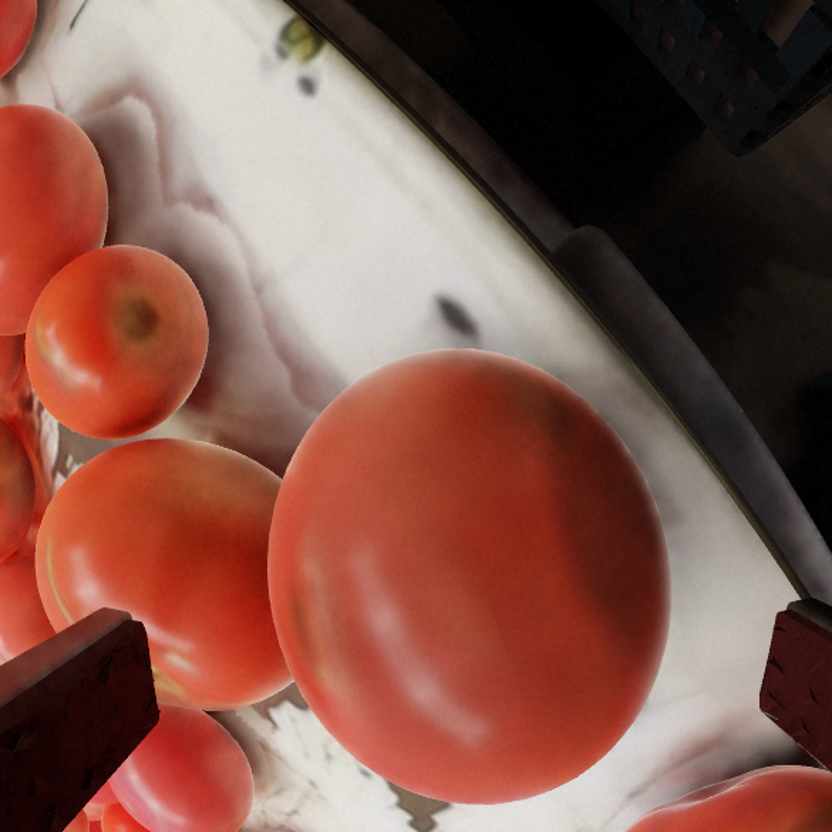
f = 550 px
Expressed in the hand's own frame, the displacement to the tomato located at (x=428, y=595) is 0.5 centimeters to the left, 1.1 centimeters up and 1.2 centimeters forward.
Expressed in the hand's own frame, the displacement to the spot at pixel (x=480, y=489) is 0.2 centimeters to the right, 2.6 centimeters up and 1.6 centimeters forward.
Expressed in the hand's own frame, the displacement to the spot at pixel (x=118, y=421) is 9.5 centimeters to the left, 3.1 centimeters up and 7.6 centimeters forward.
